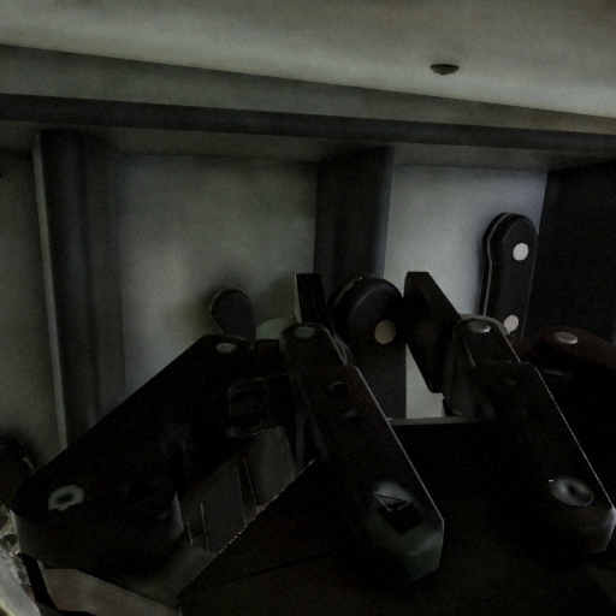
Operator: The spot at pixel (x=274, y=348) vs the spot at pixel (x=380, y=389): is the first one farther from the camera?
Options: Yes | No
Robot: No
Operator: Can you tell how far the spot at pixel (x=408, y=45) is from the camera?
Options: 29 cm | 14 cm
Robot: 14 cm
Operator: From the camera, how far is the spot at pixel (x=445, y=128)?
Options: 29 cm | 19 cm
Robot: 19 cm
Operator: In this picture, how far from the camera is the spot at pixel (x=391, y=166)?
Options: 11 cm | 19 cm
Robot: 19 cm
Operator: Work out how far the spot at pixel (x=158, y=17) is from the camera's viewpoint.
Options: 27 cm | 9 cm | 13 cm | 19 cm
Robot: 13 cm
